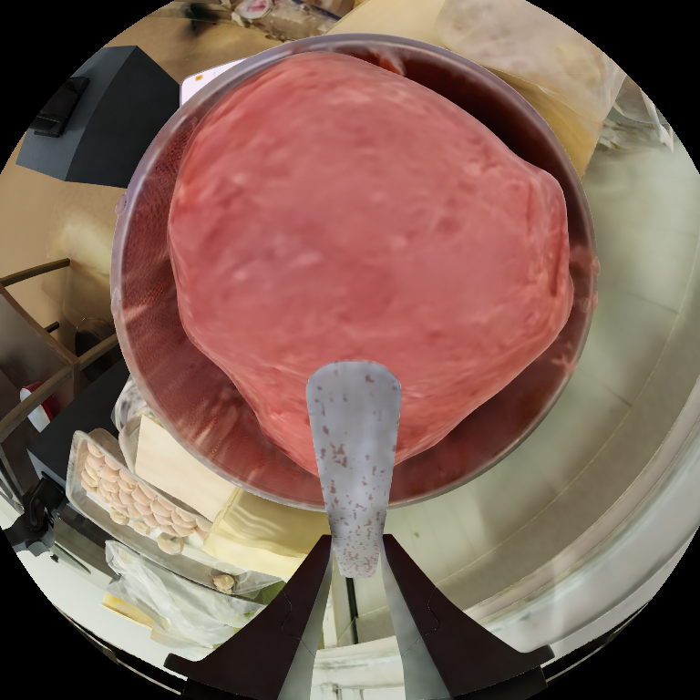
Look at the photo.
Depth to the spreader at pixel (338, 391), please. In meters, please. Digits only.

0.054

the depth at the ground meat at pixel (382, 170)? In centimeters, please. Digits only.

6.2

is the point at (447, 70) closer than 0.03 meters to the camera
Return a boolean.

false

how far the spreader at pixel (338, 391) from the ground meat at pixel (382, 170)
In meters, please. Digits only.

0.059

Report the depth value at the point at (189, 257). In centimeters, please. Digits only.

7.0

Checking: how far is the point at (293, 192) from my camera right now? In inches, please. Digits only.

2.4

